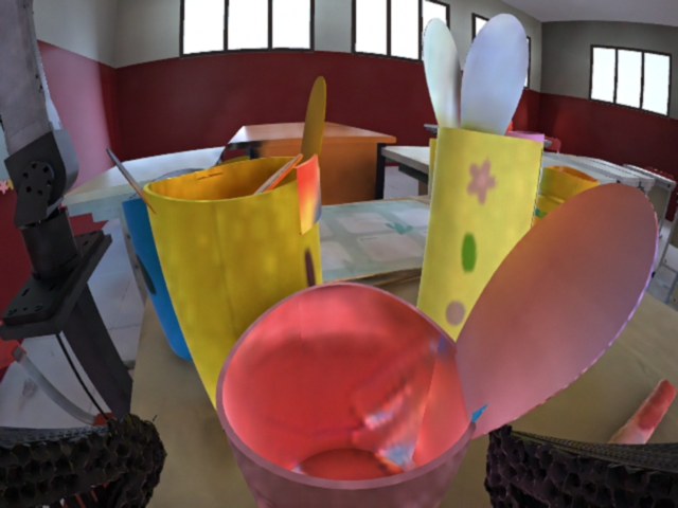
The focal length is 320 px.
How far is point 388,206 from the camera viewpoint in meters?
0.443

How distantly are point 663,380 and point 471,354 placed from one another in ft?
0.705

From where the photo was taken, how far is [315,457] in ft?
0.423

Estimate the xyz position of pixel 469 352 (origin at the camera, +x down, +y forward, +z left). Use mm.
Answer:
(23, 67, -31)

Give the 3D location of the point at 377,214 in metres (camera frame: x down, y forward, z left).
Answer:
(-0.053, 0.413, -0.051)

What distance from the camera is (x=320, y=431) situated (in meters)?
0.124

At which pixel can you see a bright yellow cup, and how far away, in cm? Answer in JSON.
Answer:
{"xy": [215, 218], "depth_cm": 8.6}

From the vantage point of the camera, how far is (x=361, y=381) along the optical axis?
111 millimetres

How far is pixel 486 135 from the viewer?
4.93 inches

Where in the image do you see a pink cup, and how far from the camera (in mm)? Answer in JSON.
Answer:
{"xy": [332, 368], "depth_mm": 108}

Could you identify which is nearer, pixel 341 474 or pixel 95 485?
pixel 95 485

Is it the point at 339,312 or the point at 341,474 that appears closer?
the point at 339,312

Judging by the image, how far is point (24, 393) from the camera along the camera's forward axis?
0.707m

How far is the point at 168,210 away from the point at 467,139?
0.417 ft

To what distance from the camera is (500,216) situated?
0.138 m

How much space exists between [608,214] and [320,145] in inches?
3.56

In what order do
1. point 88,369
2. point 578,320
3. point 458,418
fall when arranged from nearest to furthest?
point 578,320, point 458,418, point 88,369

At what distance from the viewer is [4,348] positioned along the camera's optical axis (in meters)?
0.282
